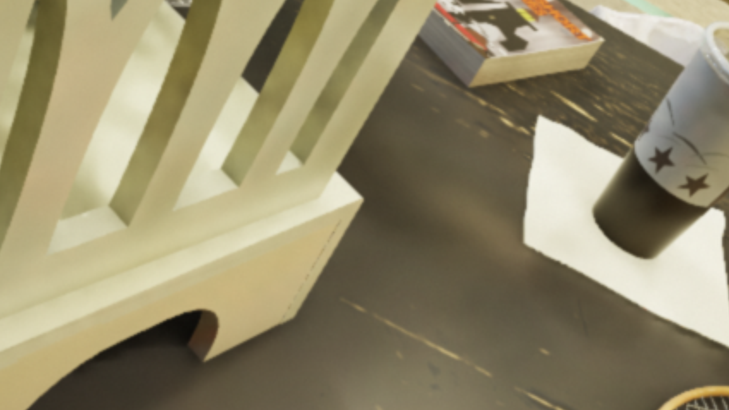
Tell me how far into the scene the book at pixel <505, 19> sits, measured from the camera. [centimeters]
89.9
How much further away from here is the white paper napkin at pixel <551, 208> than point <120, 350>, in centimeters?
26.1
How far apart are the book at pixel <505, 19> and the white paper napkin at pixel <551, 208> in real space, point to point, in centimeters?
19.8
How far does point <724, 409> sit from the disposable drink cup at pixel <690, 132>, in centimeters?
17.7
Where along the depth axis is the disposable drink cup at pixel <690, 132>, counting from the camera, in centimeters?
71.4
